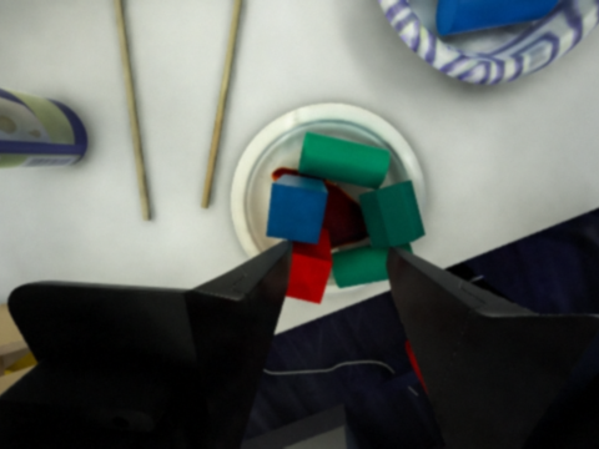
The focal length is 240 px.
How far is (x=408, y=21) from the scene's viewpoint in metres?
0.131

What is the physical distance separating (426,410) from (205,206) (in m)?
1.611

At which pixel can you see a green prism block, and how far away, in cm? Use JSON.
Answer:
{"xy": [401, 210], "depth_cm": 15.3}

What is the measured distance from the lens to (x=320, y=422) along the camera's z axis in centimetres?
121.1

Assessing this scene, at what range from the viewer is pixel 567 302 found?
1.006 meters

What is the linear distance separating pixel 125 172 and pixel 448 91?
0.867ft

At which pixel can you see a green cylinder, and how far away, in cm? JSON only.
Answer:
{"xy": [361, 162], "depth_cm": 15.7}

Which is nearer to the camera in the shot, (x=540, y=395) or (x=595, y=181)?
(x=540, y=395)

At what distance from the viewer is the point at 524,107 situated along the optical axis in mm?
172

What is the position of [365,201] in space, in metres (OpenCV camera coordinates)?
(0.047, -0.016, 0.165)

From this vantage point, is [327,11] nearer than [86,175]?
Yes

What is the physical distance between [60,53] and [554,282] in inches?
62.03

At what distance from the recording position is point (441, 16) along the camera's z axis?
0.151 metres

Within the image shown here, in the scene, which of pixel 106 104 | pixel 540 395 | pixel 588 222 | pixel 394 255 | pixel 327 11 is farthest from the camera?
pixel 588 222

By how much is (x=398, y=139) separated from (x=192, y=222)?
181mm

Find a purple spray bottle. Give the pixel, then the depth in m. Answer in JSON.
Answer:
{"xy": [11, 126], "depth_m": 0.149}

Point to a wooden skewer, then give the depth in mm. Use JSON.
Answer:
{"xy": [124, 45], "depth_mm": 176}

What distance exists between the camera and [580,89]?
0.166 meters

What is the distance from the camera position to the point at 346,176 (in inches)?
6.45

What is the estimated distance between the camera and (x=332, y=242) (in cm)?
19.5

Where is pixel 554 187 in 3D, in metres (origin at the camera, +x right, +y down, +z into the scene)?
(0.212, -0.031, 0.185)

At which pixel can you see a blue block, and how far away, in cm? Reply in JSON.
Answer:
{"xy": [297, 207], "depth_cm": 12.7}
